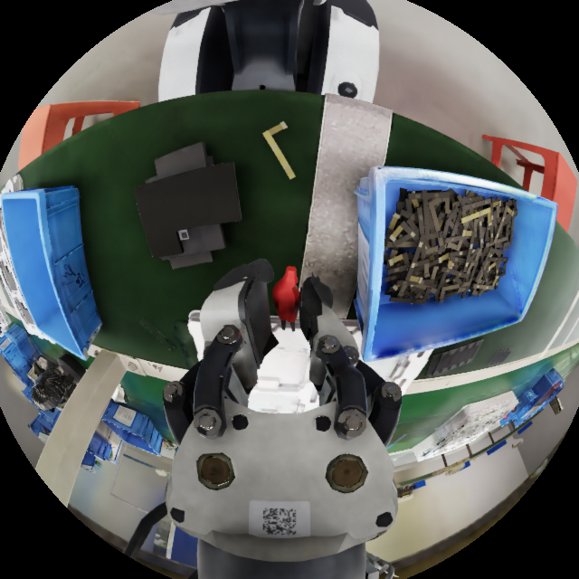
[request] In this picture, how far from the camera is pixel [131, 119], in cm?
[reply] Around 10.4 cm.
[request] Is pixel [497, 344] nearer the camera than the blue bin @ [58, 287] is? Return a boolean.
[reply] False
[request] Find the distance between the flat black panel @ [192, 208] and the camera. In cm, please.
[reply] Around 13.4 cm.
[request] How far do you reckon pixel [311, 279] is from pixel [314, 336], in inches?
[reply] Around 1.4 in.
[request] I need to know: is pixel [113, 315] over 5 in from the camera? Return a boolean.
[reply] True
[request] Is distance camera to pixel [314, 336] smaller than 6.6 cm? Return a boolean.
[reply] False
